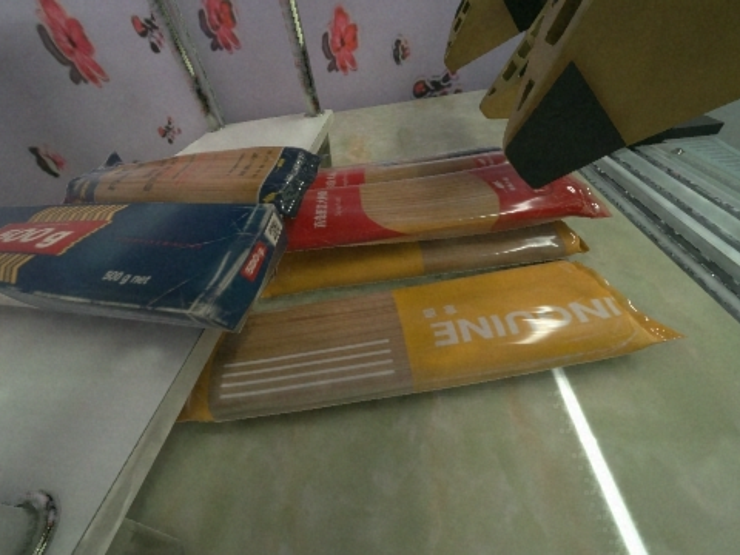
[request] Going by depth from the camera, is the surface at column 615, row 230 the nearer one relative to the yellow pasta bag seen at column 336, row 363?
[reply] no
[request] Which one's nearer, the surface at column 736, row 252 or the surface at column 122, row 410?
[reply] the surface at column 122, row 410
[request] For the blue spaghetti box seen at column 213, row 267 and the surface at column 276, row 381, whose distance to the camera is larger?
[reply] the surface at column 276, row 381
[request] How far from the blue spaghetti box seen at column 213, row 267 is the surface at column 296, row 529? Spell it out.
[reply] fourteen centimetres
[request] Hey, which is nearer the camera, the surface at column 252, row 376 or the surface at column 222, row 56?
[reply] the surface at column 252, row 376
